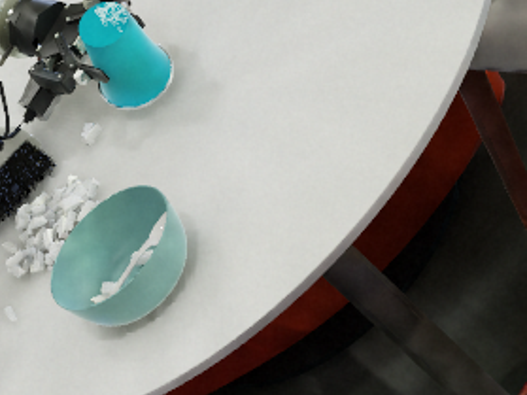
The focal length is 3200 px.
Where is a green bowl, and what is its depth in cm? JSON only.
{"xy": [112, 233], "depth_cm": 362.1}
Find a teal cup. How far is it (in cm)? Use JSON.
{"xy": [131, 57], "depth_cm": 372.7}
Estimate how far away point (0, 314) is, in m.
3.75
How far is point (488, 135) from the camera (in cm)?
411.9
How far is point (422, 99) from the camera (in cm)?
342.1
